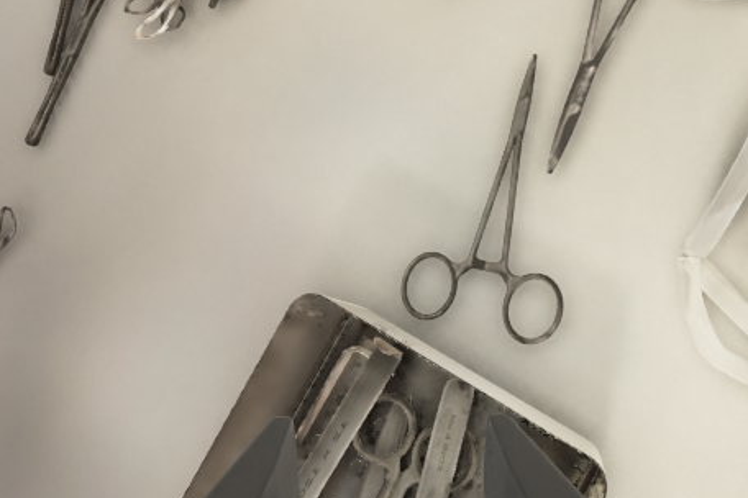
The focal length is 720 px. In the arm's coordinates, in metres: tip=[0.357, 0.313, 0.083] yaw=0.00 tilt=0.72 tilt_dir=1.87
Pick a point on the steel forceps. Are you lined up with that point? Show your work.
Steel forceps: at (512, 284)
Going straight down, the gripper lands at: (508, 395)
Offset right in the picture ≈ 0.003 m
Offset up in the picture ≈ 0.045 m
Picture right, in the arm's axes = (cos(yaw), sin(yaw)) = (cos(0.00), sin(0.00)) = (1.000, 0.000)
Picture up, in the arm's axes = (-sin(yaw), cos(yaw)) = (0.000, 1.000)
Move = offset right · picture right + offset up · picture up = 0.003 · (1.000, 0.000) + 0.045 · (0.000, 1.000) = (0.003, 0.045) m
Target = tip + move = (0.357, 0.313) + (0.003, 0.045) = (0.360, 0.358) m
Distance to move = √(0.003² + 0.045²) = 0.045 m
Lined up (within 0.02 m)? 0.045 ≥ 0.02, so no
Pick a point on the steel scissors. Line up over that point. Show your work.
Steel scissors: at (373, 470)
Going straight down, the gripper lands at: (508, 395)
Offset right in the picture ≈ -0.055 m
Offset up in the picture ≈ -0.029 m
Picture right, in the arm's axes = (cos(yaw), sin(yaw)) = (cos(0.00), sin(0.00)) = (1.000, 0.000)
Picture up, in the arm's axes = (-sin(yaw), cos(yaw)) = (0.000, 1.000)
Move = offset right · picture right + offset up · picture up = -0.055 · (1.000, 0.000) + (-0.029) · (0.000, 1.000) = (-0.055, -0.029) m
Target = tip + move = (0.357, 0.313) + (-0.055, -0.029) = (0.302, 0.284) m
Distance to move = √((-0.055)² + (-0.029)²) = 0.062 m
Lined up before the move (within 0.02 m)? 0.062 ≥ 0.02, so no
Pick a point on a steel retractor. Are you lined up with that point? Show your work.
Steel retractor: at (330, 449)
Going straight down, the gripper lands at: (508, 395)
Offset right in the picture ≈ -0.071 m
Offset up in the picture ≈ -0.020 m
Picture right, in the arm's axes = (cos(yaw), sin(yaw)) = (cos(0.00), sin(0.00)) = (1.000, 0.000)
Picture up, in the arm's axes = (-sin(yaw), cos(yaw)) = (0.000, 1.000)
Move = offset right · picture right + offset up · picture up = -0.071 · (1.000, 0.000) + (-0.020) · (0.000, 1.000) = (-0.071, -0.020) m
Target = tip + move = (0.357, 0.313) + (-0.071, -0.020) = (0.286, 0.293) m
Distance to move = √((-0.071)² + (-0.020)²) = 0.074 m
Lined up (within 0.02 m)? 0.074 ≥ 0.02, so no
